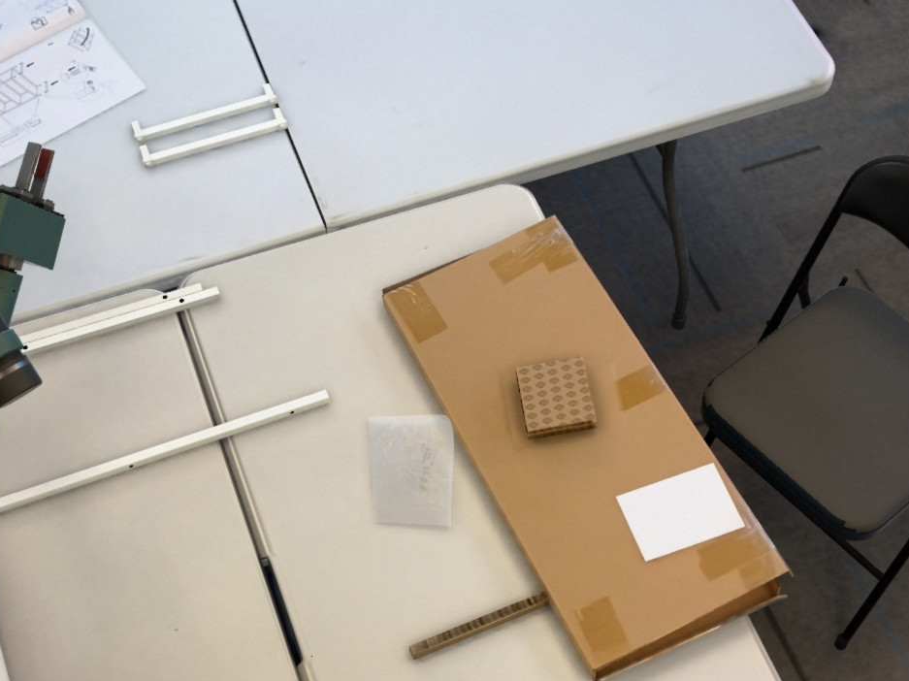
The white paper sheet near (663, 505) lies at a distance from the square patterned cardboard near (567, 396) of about 0.21 m.
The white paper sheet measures 0.15 m across.
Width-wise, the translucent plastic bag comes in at 0.12 m.
